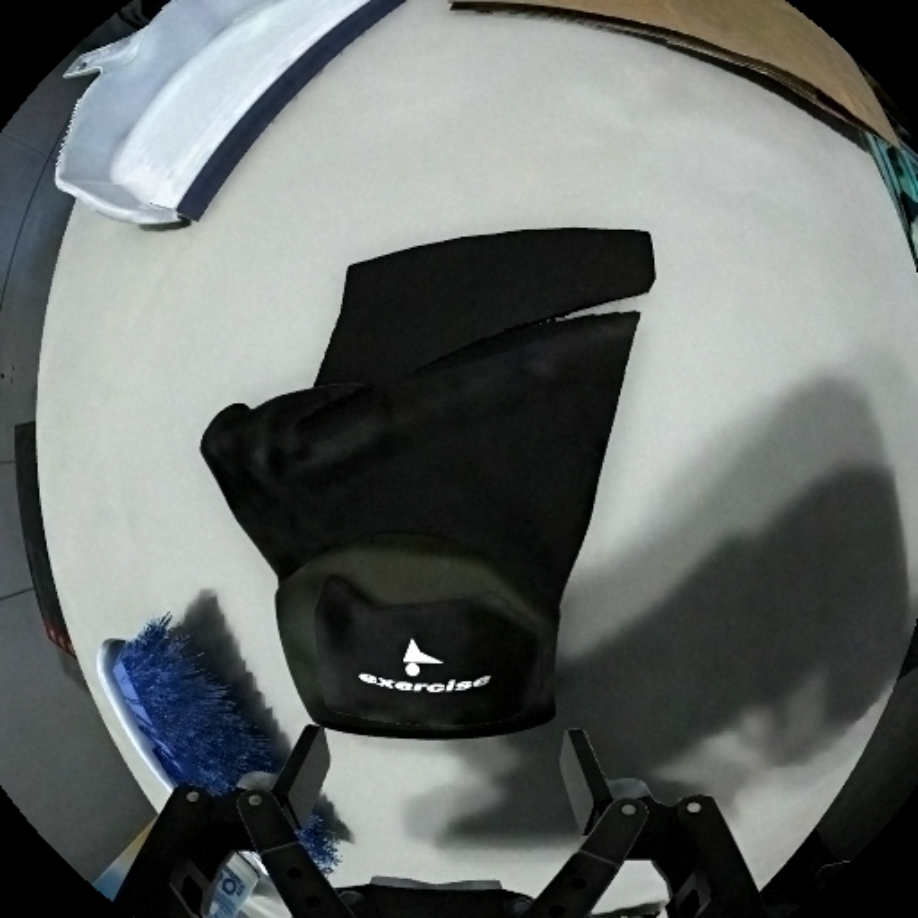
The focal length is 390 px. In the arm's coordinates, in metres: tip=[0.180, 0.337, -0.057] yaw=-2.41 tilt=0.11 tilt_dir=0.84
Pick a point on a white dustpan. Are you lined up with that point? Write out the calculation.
White dustpan: at (171, 155)
Going straight down, the gripper lands at: (448, 715)
Offset right in the image ≈ -0.171 m
Offset up in the image ≈ 0.288 m
Image right, in the arm's axes = (cos(yaw), sin(yaw)) = (cos(-2.41), sin(-2.41)) = (-0.744, -0.668)
Image up, in the arm's axes = (-sin(yaw), cos(yaw)) = (0.668, -0.744)
Move = offset right × image right + offset up × image up = -0.171 × (-0.744, -0.668) + 0.288 × (0.668, -0.744) = (0.320, -0.100) m
Goal = tip + move = (0.180, 0.337) + (0.320, -0.100) = (0.500, 0.237) m
Length of the move = √(0.320² + (-0.100)²) = 0.335 m
Lined up (within 0.02 m)? 0.335 ≥ 0.02, so no
